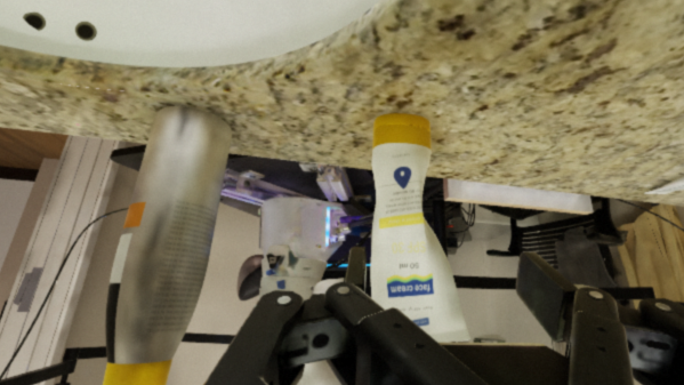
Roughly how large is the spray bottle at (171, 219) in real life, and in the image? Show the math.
True span ≈ 16.5 cm
Endpoints: (135, 363), (199, 109)
Span in pixels = √((199 - 135)² + (363 - 109)²) = 262 px
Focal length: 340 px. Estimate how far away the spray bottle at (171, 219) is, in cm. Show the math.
Depth = focal length · true span / span in pixels = 340 · 16.5 / 262 = 21.4 cm
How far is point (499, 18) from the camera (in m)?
0.17
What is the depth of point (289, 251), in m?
0.60
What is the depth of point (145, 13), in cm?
24.2
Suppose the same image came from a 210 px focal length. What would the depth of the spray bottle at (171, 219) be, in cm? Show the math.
Depth = focal length · true span / span in pixels = 210 · 16.5 / 262 = 13.2 cm
